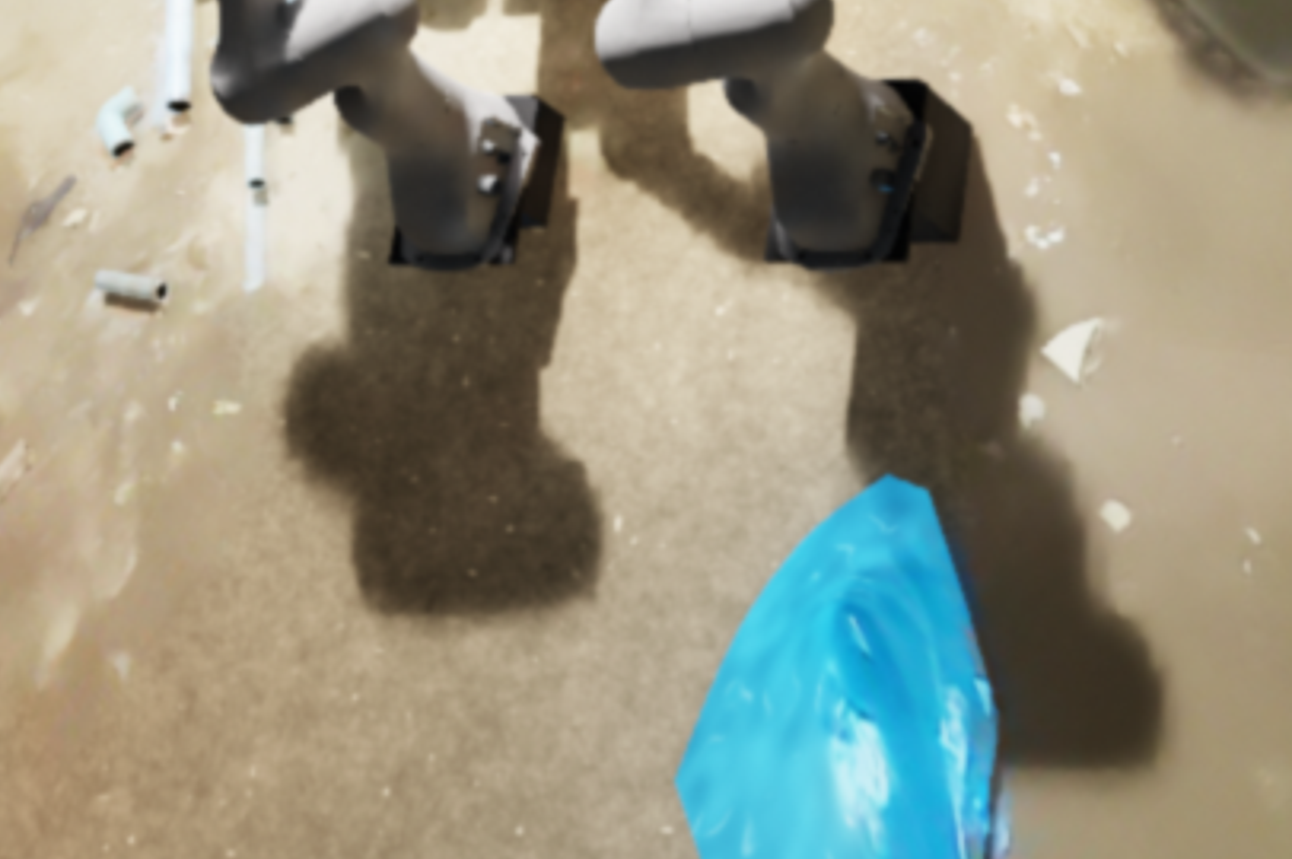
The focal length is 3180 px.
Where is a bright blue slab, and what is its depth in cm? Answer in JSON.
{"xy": [841, 816], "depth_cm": 331.5}
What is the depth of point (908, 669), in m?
3.340
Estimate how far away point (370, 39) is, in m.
3.439
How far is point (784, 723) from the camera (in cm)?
338.2
